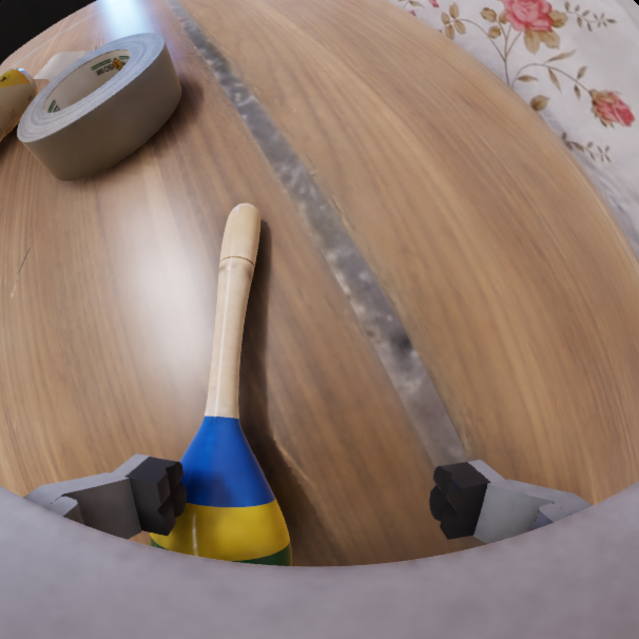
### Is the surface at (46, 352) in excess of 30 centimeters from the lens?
Nope

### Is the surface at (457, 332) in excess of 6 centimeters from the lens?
Yep

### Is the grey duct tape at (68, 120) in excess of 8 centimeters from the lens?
Yep

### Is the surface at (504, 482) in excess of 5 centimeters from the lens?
Yep

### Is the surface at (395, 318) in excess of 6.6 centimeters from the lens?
Yep

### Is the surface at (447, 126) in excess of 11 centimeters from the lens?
Yep

